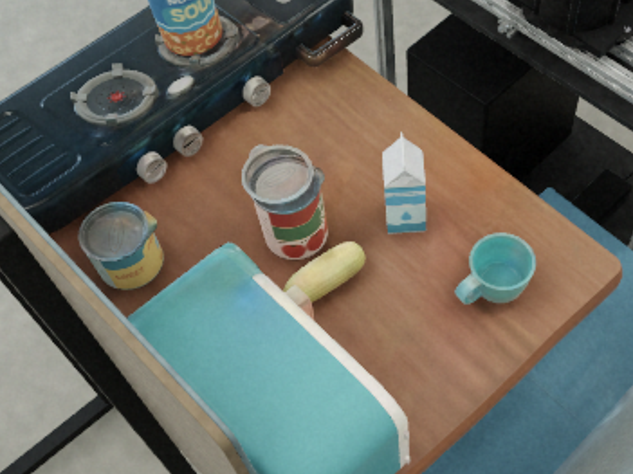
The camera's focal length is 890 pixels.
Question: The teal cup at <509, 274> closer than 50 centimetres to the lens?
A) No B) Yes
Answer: A)

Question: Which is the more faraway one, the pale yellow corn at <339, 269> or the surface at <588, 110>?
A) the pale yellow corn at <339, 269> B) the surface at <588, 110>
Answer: B)

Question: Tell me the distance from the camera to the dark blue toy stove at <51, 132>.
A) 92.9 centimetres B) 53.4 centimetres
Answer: A)

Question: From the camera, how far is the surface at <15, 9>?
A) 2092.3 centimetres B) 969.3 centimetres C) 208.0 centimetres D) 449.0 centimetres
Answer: C)

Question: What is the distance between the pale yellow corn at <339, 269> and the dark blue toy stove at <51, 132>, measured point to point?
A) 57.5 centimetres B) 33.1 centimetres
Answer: B)

